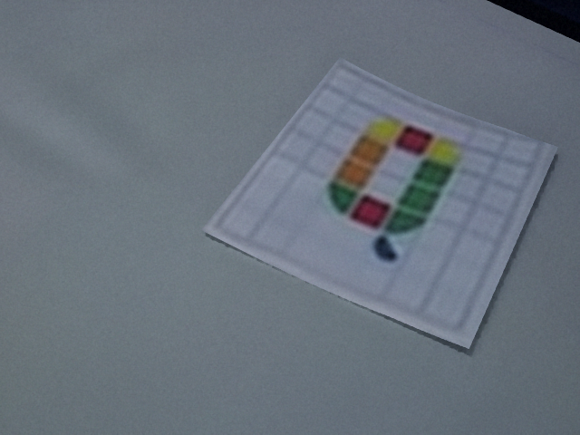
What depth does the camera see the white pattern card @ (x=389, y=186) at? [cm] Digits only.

23.9

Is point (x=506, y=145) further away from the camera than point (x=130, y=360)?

Yes.

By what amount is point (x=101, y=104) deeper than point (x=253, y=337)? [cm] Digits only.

6.0

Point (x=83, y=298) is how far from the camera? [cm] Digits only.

22.1

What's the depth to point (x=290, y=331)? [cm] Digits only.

21.0

